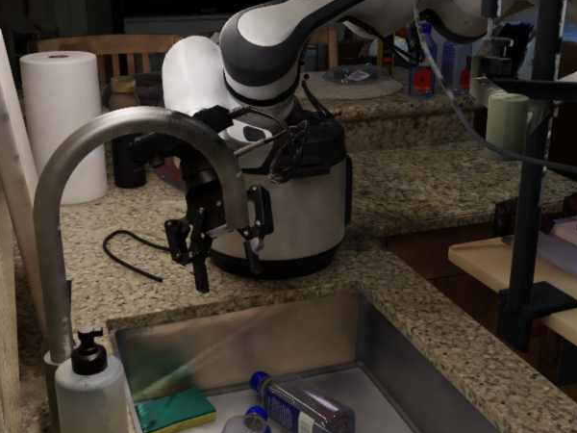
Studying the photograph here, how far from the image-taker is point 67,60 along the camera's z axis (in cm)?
144.3

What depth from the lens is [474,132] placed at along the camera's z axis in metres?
0.74

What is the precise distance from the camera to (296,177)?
110.9cm

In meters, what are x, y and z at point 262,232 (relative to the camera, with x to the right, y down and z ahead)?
(-0.032, 0.019, 0.921)

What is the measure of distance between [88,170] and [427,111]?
85.8 centimetres

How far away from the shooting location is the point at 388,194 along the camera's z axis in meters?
1.59

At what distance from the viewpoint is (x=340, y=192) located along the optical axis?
1.21m

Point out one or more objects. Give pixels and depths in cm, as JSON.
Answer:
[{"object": "soap bottle", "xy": [88, 375], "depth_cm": 64.0}]

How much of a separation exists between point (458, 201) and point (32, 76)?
0.86 m

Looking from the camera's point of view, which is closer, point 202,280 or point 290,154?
point 202,280

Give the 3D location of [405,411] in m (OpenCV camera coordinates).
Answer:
(0.171, 0.284, 1.121)

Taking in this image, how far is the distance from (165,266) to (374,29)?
1.662 feet

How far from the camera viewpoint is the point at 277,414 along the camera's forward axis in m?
1.08

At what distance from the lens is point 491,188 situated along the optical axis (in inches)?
64.15

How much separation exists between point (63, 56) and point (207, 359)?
0.71 meters

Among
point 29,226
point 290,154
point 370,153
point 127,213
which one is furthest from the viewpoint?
point 370,153

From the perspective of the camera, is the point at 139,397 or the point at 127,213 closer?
the point at 139,397

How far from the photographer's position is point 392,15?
42.71 inches
